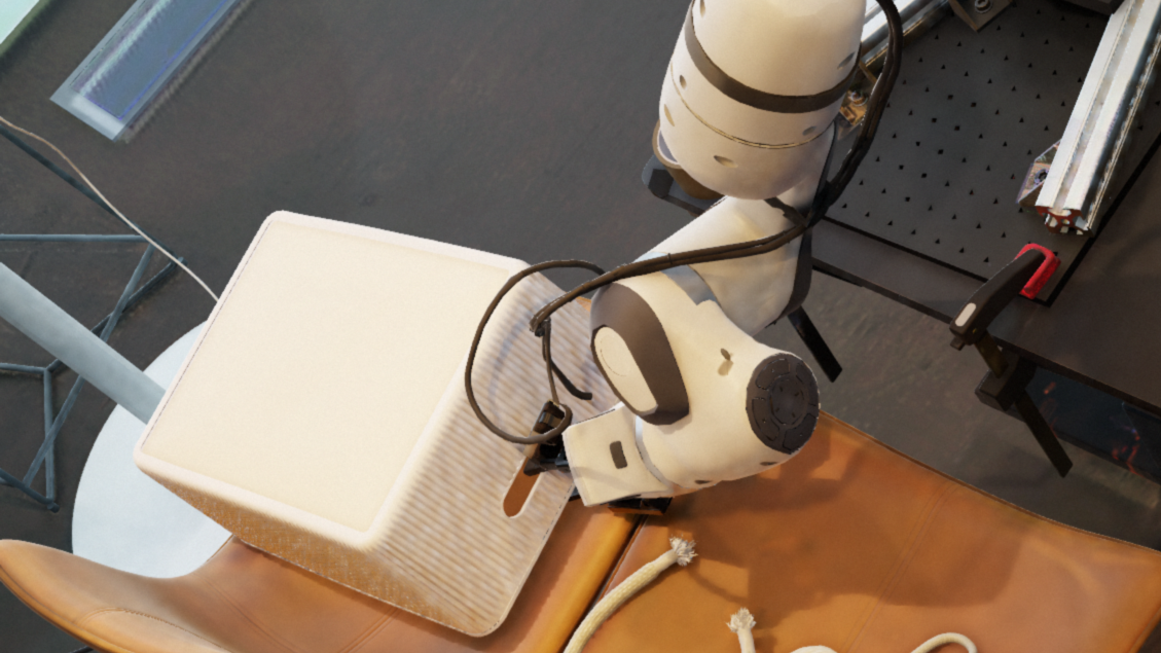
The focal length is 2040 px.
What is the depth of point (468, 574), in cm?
166.7
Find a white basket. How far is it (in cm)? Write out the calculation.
Pixel: (329, 316)
Opposite edges: (302, 567), (469, 247)
Size in pixels = sqrt((469 - 302)^2 + (567 - 247)^2) = 361 px
Actual size: about 32.7 cm
Distance from the camera = focal length * actual size / size in pixels = 2040 * 32.7 / 361 = 184.8 cm
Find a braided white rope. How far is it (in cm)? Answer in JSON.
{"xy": [684, 553], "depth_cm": 167.9}
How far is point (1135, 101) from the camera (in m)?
1.618
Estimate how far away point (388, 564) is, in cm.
162.0
